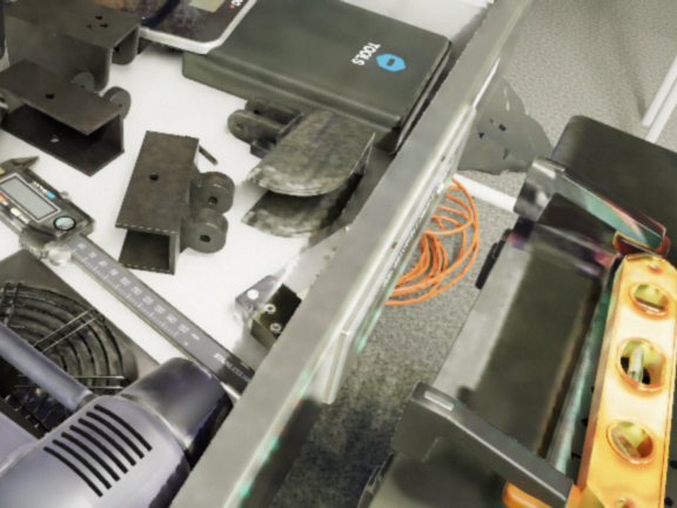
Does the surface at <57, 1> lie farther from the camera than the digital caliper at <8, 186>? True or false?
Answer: True
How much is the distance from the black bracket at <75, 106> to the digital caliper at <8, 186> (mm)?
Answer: 61 mm
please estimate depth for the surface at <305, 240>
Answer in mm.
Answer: 462 mm
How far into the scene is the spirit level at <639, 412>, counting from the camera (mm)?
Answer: 440 mm
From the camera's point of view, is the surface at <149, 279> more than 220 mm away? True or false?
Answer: True
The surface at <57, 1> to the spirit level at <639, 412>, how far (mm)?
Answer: 436 mm
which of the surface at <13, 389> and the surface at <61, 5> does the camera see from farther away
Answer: The surface at <61, 5>
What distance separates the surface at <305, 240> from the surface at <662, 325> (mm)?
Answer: 225 mm
